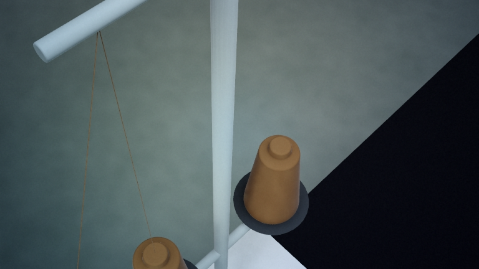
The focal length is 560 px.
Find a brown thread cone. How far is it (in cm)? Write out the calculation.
Position in the image: (270, 168)
Opposite edges: (248, 178), (299, 180)
Apparent span = sqrt((299 - 248)**2 + (180 - 178)**2) = 51 px
Physical span ~ 5.5 cm
Depth = focal length * physical span / apparent span = 560 * 5.5 / 51 = 60.4 cm
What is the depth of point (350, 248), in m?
1.64
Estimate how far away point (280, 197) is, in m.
0.59
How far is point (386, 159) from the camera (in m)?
1.81
